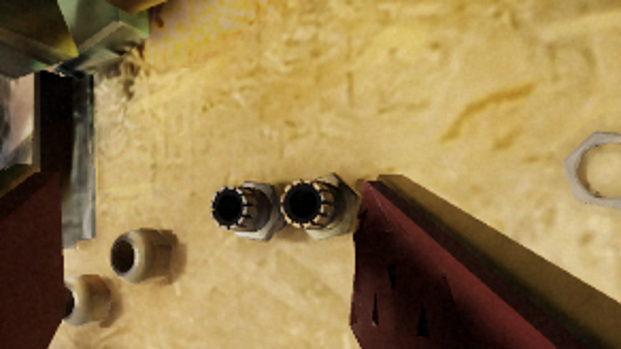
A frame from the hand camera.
What is the distance between the camera and the cap at pixel [145, 245] (millimeters)? Approx. 277 millimeters.
Which one is less deep in the scene, pixel [124, 260] or pixel [605, 273]? Pixel [605, 273].
Is it pixel [351, 173] or pixel [194, 109] that's farther from the camera? Pixel [194, 109].
Report the depth value at pixel [173, 211]. Report lengths in millimeters. Approx. 298 millimeters.
From this vantage point, how far off is pixel [305, 52] (millimeters)? Approx. 276 millimeters.
Give me the direct distance from pixel [351, 173] to pixel [124, 260]. Report lengths in millimeters. Approx. 135 millimeters.
How far away from the viewer does pixel [258, 41] sit (millimeters)? Approx. 288 millimeters.
